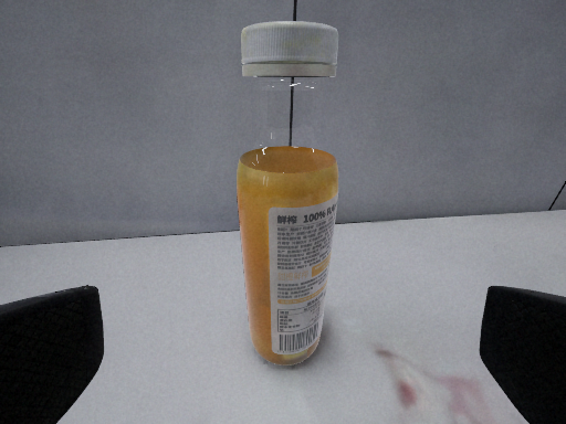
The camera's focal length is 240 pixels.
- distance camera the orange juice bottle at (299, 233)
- The distance between the lens and the orange juice bottle at (299, 233) is 11.1 centimeters.
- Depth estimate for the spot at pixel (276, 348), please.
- Looking through the camera, the spot at pixel (276, 348) is about 15.2 centimeters away.
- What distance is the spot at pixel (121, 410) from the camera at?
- The scene depth at the spot at pixel (121, 410) is 14.3 centimeters.
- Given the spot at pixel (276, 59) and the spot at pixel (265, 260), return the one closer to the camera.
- Of the spot at pixel (265, 260) and the spot at pixel (276, 59), the one nearer the lens is the spot at pixel (276, 59).
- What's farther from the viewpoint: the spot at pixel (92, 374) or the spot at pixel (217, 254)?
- When the spot at pixel (92, 374) and the spot at pixel (217, 254) are compared by camera distance, the farther is the spot at pixel (217, 254).
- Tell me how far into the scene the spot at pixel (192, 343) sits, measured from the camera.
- The spot at pixel (192, 343) has a depth from the camera of 18.0 centimeters.
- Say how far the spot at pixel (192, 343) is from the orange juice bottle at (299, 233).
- distance from the spot at pixel (192, 343) to the orange juice bottle at (299, 233) is roughly 13.4 centimeters
